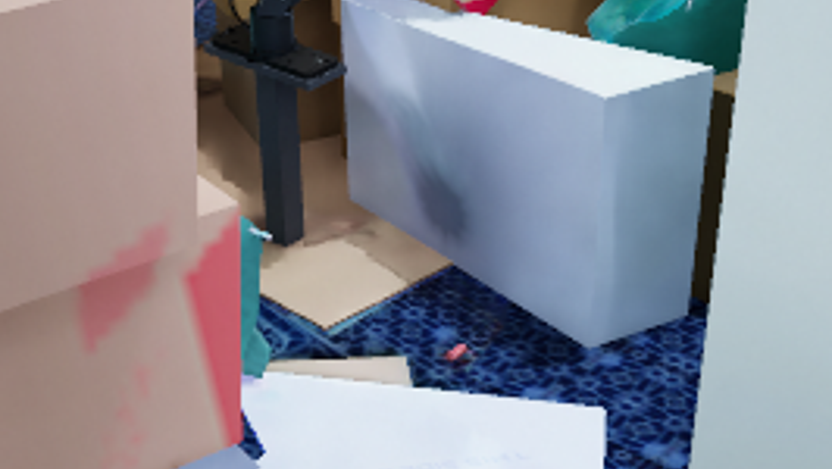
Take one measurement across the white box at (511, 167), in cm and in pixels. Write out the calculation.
Actual size: about 38.3 cm
Edges: (485, 284), (543, 28)
Size in the image = sqrt((543 - 485)^2 + (284 - 28)^2) = 262 px
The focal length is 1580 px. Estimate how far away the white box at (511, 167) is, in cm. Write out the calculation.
Distance = focal length * actual size / size in the image = 1580 * 38.3 / 262 = 231.0 cm
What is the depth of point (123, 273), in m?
1.460
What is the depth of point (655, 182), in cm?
211.7
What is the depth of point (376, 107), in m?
2.400
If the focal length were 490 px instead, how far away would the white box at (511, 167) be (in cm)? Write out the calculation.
Distance = focal length * actual size / size in the image = 490 * 38.3 / 262 = 71.6 cm
